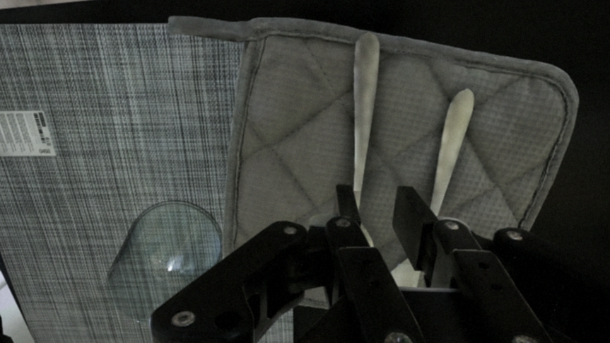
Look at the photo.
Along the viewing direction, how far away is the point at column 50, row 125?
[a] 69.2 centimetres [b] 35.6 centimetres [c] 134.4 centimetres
[b] 35.6 centimetres
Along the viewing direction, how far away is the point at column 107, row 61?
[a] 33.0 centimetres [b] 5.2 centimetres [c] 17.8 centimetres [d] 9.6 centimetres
[a] 33.0 centimetres
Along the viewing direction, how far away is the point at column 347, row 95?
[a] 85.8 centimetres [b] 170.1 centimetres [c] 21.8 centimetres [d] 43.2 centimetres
[c] 21.8 centimetres
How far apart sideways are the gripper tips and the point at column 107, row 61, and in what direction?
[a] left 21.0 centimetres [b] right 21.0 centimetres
[a] left 21.0 centimetres
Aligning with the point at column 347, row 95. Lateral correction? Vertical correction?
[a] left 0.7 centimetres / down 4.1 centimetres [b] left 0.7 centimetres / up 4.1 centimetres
[b] left 0.7 centimetres / up 4.1 centimetres
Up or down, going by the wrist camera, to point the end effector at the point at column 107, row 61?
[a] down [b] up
[b] up
